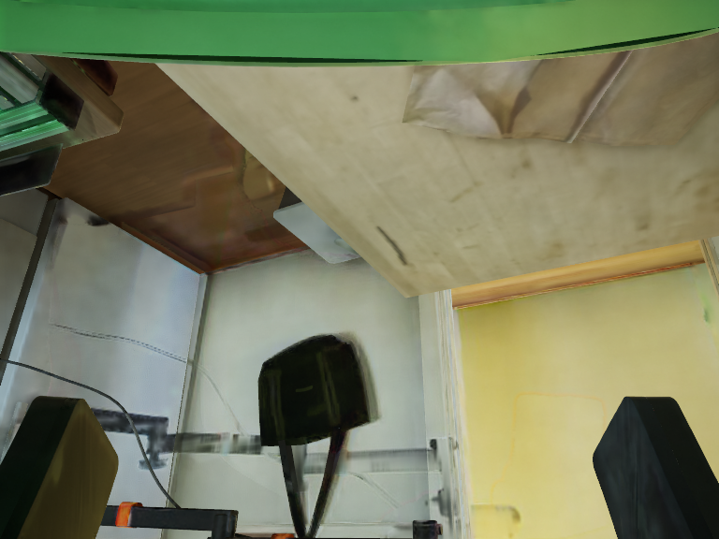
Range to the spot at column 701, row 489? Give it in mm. 73 millimetres
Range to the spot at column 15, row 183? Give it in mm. 546 millimetres
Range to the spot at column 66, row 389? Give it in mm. 1789 millimetres
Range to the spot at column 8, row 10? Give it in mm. 53 millimetres
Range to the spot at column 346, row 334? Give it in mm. 2042 millimetres
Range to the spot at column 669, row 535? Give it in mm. 73 millimetres
